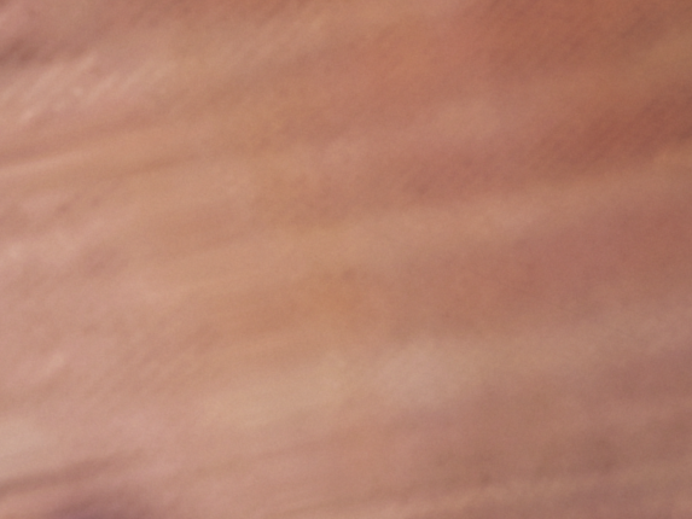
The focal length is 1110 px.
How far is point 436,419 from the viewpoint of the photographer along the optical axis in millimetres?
232

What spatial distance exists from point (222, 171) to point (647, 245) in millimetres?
92

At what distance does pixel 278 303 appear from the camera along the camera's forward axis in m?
0.235

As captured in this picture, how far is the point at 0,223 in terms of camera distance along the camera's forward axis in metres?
0.237

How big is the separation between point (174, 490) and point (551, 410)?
0.263 feet

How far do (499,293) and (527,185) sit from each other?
0.024 m

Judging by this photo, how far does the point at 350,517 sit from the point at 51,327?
0.074m

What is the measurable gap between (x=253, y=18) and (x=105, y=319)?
0.237 feet

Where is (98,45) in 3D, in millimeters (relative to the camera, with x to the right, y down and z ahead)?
(-54, -46, 242)

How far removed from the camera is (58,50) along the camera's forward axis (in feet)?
0.793

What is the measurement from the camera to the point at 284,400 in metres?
0.233

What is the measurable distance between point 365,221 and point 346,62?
1.38 inches

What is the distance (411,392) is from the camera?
233mm

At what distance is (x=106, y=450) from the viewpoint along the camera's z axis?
0.760 feet

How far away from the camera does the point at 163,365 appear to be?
234 mm

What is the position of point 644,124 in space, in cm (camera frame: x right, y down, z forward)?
(6.4, -2.9, 23.9)

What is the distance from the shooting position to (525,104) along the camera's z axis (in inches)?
9.45

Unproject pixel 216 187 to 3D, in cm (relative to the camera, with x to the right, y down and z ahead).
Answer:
(-2.8, -1.5, 23.8)
